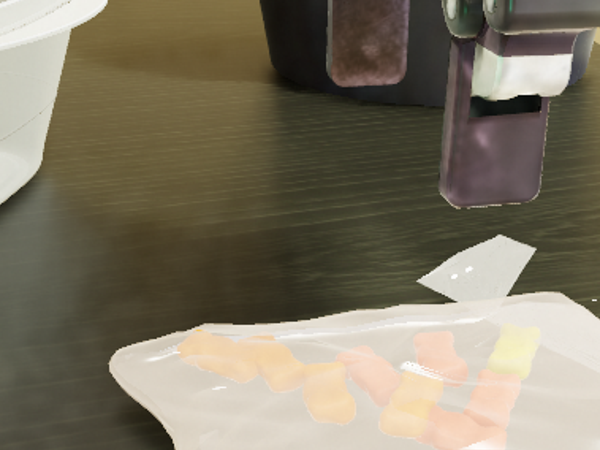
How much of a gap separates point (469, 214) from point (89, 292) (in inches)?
5.99

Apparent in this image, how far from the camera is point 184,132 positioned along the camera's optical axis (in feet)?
1.889

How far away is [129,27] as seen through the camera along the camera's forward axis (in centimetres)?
75.4

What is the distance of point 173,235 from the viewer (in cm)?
46.7

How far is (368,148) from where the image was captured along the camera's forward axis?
0.555 meters

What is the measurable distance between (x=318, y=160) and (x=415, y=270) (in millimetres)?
117

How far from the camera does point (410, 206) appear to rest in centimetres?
49.1

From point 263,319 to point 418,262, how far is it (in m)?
0.069

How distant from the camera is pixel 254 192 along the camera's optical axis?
50.6 cm

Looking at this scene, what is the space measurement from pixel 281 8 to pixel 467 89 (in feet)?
1.250

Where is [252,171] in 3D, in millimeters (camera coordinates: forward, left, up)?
(528, 20, 22)

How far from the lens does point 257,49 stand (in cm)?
70.8

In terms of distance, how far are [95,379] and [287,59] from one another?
30.6 cm

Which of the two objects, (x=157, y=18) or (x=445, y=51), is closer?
(x=445, y=51)

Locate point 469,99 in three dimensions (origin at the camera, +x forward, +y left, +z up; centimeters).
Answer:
(25.7, -3.5, 2.6)

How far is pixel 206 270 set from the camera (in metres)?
0.439

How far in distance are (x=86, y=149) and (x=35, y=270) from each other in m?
0.125

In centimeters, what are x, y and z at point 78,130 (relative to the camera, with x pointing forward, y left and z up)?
(57.8, 10.2, 4.3)

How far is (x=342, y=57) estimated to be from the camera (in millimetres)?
346
